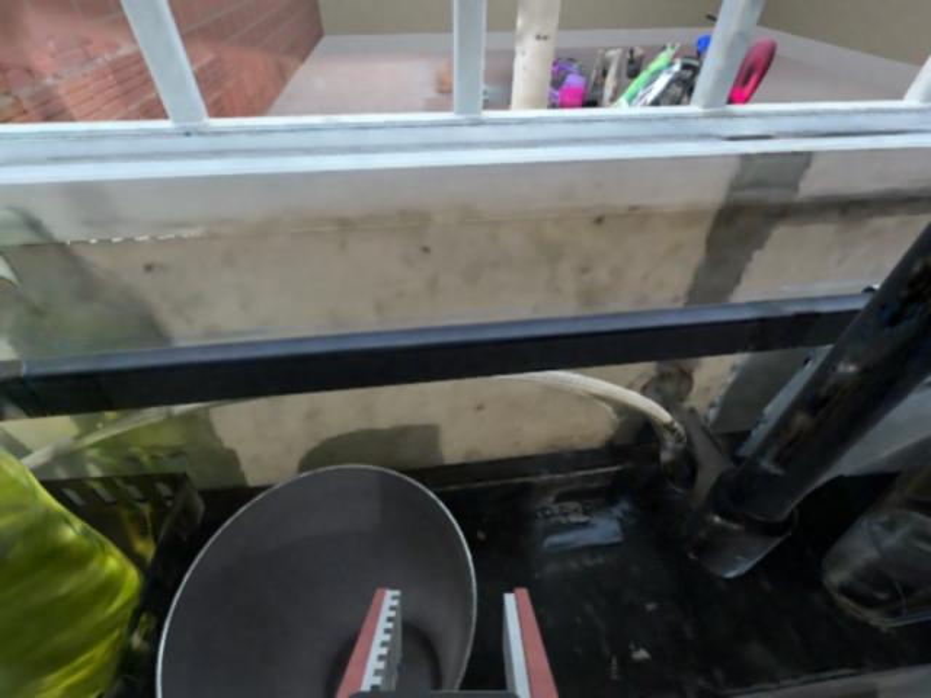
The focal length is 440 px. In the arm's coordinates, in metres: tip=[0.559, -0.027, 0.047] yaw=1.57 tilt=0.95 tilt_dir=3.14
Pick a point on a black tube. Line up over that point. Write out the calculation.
Black tube: at (805, 436)
Going straight down, the gripper lands at: (453, 650)
Offset right in the picture: about 0.125 m
Offset up in the picture: about 0.054 m
Picture right, in the arm's axes = (cos(yaw), sin(yaw)) = (cos(1.57), sin(1.57)) = (0.001, 1.000)
Picture up, in the arm's axes = (-sin(yaw), cos(yaw)) = (-1.000, 0.001)
Move = offset right * picture right + offset up * picture up = 0.125 * (0.001, 1.000) + 0.054 * (-1.000, 0.001) = (-0.054, 0.125) m
New position = tip + move = (0.559, -0.027) + (-0.054, 0.125) = (0.505, 0.098) m
Length of the move = sqrt((-0.054)^2 + 0.125^2) = 0.136 m
Lined up to begin with (within 0.02 m)? 0.136 >= 0.02, so no
